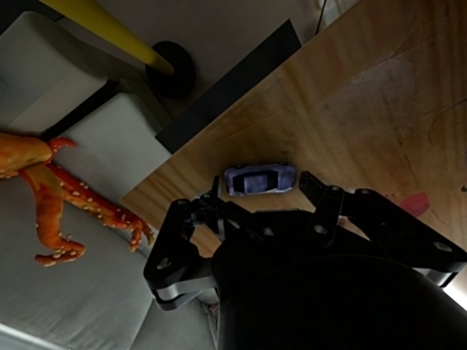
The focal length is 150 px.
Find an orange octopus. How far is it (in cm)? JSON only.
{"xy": [54, 179], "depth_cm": 55.9}
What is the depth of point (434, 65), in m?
0.13
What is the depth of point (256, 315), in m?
0.04
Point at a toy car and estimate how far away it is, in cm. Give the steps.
Position in the image: (271, 181)
Edge pixels: (225, 181), (296, 175)
Apparent size = sqrt((296 - 225)**2 + (181 - 175)**2) = 71 px
Real size ~ 7.5 cm
Distance = focal length * real size / apparent size = 150 * 7.5 / 71 = 15.8 cm
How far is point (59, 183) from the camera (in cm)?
57.0
